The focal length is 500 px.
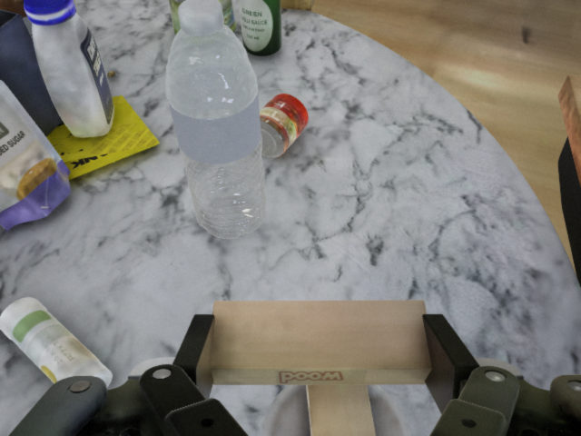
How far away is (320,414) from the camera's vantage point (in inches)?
8.09

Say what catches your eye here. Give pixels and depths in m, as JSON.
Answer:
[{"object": "yellow packet", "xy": [105, 145], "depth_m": 0.509}, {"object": "clear plastic water bottle", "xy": [227, 200], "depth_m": 0.396}, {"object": "small white bottle", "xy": [40, 346], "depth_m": 0.343}, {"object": "yellow leaflet", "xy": [82, 165], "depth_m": 0.490}, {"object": "wooden block", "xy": [344, 336], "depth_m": 0.168}]

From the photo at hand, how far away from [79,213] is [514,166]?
0.416m

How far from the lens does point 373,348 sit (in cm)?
16.6

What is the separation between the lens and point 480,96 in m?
1.764

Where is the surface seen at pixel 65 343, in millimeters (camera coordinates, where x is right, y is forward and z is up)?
(-155, 346, -87)

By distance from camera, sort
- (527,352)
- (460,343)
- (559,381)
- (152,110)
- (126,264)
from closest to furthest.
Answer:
(559,381) → (460,343) → (527,352) → (126,264) → (152,110)

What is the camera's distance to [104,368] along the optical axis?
0.343 m

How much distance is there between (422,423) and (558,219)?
1267 mm

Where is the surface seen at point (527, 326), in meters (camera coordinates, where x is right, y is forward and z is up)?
(0.181, 0.382, -0.083)

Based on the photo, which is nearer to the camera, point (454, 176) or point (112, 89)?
point (454, 176)

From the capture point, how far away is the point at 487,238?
436mm

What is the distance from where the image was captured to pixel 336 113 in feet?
1.793

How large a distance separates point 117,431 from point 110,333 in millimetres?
278

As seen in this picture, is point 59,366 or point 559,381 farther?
point 59,366

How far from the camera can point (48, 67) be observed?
1.469ft

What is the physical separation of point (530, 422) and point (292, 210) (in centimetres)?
34.4

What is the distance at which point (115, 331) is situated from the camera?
38.3cm
